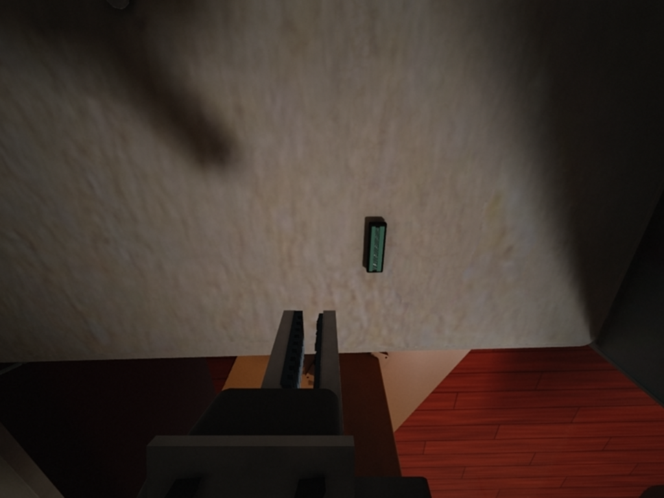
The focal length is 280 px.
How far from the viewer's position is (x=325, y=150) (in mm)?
176

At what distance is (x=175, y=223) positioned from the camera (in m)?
0.196

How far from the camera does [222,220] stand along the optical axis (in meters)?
0.196

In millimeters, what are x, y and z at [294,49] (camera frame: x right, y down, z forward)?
(-21, -110, 153)

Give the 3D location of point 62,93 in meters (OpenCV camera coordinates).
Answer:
(-0.157, -0.091, 0.162)

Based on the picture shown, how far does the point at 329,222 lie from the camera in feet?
0.645

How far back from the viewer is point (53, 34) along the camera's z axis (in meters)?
0.150

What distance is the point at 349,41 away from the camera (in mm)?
152

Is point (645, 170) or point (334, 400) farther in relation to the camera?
point (645, 170)

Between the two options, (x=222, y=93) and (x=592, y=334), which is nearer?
(x=222, y=93)

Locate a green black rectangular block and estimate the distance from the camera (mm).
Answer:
(377, 230), 194 mm

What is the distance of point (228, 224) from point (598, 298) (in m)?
0.298

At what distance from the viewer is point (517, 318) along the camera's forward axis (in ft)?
0.770

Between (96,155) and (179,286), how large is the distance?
4.04 inches

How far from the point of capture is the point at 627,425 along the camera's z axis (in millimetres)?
1306

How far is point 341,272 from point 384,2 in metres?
0.164

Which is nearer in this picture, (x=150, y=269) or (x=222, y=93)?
(x=222, y=93)

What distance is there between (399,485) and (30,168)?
0.263 meters
